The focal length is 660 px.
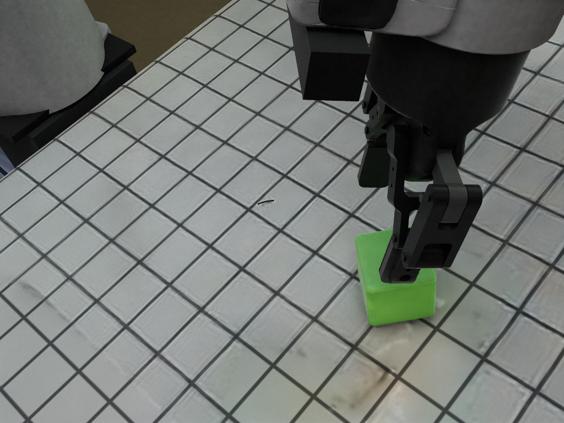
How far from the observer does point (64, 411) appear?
483 millimetres

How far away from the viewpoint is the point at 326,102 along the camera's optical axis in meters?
0.648

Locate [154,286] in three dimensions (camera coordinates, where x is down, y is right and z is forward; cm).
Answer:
(6.1, -10.4, 54.0)

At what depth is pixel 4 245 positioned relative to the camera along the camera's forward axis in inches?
23.34

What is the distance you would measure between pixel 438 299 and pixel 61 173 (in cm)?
37.4

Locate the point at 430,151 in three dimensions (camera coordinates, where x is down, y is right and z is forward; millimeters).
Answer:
(-30, 74, 329)

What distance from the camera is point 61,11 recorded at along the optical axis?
667mm

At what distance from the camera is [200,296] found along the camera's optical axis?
1.731 feet

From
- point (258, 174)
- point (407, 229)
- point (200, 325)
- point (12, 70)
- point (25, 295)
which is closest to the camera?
point (407, 229)

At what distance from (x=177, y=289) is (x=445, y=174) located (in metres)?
0.280

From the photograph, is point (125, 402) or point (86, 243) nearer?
point (125, 402)

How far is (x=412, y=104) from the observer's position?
1.035ft

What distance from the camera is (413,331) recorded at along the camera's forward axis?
18.94 inches

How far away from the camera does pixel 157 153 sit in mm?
638

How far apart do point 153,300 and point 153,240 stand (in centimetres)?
6.1

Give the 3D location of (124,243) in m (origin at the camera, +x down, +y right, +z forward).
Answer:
(0.027, -0.136, 0.574)

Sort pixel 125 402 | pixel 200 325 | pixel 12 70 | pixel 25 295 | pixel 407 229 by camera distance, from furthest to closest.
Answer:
pixel 12 70
pixel 25 295
pixel 200 325
pixel 125 402
pixel 407 229

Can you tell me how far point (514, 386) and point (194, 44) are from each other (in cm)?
49.3

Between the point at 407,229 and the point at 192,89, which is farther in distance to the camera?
the point at 192,89

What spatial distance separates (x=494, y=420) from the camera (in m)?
0.433

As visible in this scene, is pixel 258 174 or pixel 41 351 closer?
pixel 41 351

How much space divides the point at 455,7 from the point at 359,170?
0.193 metres

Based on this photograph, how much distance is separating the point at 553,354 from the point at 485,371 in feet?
0.157
